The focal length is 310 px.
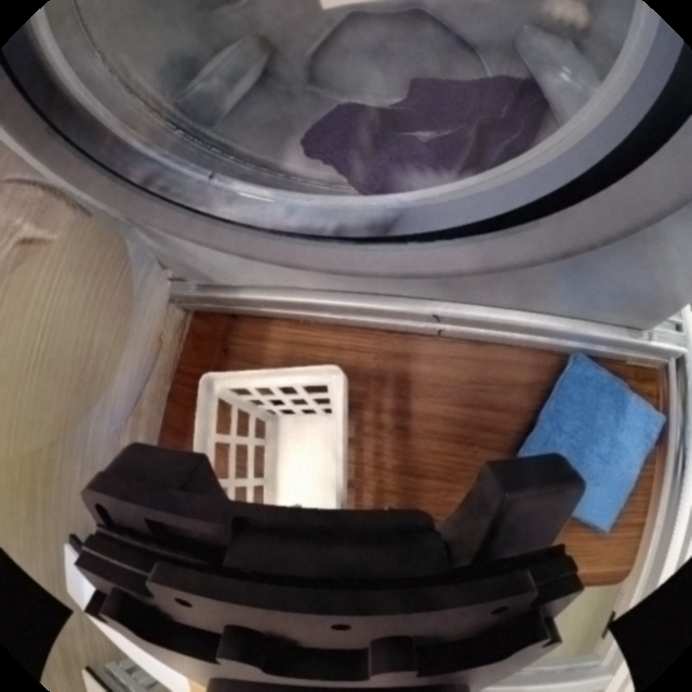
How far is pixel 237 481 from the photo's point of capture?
0.20 metres

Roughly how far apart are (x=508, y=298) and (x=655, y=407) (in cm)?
16.6

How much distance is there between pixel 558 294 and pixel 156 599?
0.642 ft

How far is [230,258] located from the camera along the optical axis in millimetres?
193

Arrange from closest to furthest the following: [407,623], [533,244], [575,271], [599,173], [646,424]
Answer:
[407,623], [599,173], [533,244], [575,271], [646,424]

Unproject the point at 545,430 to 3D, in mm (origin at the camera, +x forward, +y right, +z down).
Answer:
(178, 135, 57)

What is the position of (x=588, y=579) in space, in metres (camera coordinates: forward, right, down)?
(0.135, 0.179, 0.172)

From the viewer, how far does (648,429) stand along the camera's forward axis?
0.15 metres

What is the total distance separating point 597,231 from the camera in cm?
6.9

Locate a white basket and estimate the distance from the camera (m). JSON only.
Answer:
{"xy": [291, 457], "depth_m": 0.223}

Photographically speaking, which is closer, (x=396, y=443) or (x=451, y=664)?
(x=451, y=664)

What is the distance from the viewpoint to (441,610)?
0.03 meters

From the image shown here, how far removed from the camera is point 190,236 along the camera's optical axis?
127mm

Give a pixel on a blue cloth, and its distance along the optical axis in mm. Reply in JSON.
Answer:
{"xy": [600, 413], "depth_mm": 168}

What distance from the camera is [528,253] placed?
9.2cm

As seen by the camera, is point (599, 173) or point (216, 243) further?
point (216, 243)

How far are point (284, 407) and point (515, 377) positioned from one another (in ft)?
0.54

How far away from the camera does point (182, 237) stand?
127 mm

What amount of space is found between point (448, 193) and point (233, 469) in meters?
0.21
